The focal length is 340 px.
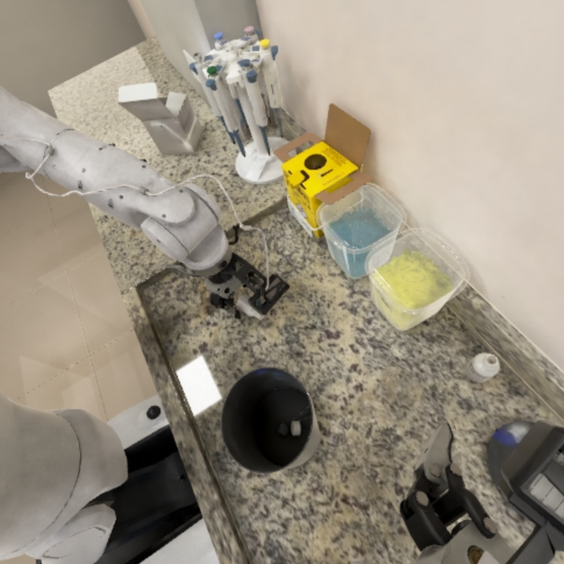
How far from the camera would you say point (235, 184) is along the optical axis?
2.935 feet

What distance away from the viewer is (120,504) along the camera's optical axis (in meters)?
1.05

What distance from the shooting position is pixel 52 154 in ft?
1.52

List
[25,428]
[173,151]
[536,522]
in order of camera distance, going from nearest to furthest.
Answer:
[536,522], [25,428], [173,151]

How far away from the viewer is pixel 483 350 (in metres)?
0.61

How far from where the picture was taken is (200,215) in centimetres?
48.9

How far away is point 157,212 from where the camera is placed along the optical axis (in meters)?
0.46

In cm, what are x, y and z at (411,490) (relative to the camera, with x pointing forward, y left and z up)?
(22.6, -8.5, -13.7)

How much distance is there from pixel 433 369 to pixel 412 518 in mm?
446

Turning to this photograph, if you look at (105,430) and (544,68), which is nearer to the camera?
(544,68)

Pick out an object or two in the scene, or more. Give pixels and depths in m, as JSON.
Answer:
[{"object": "dark grey container", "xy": [258, 404], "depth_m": 0.640}, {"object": "open white carton", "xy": [145, 106], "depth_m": 0.834}, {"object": "hanging pipette", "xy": [218, 86], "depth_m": 0.657}]

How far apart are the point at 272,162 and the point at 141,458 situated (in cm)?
108.9

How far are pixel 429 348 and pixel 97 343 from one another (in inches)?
67.20

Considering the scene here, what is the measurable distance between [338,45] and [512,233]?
0.40 metres

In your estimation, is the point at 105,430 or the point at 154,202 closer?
the point at 154,202

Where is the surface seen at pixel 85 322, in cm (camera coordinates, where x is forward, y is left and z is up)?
(187.0, 106.7, -22.0)

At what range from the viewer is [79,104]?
124.4 cm

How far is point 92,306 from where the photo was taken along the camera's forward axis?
1.91 metres
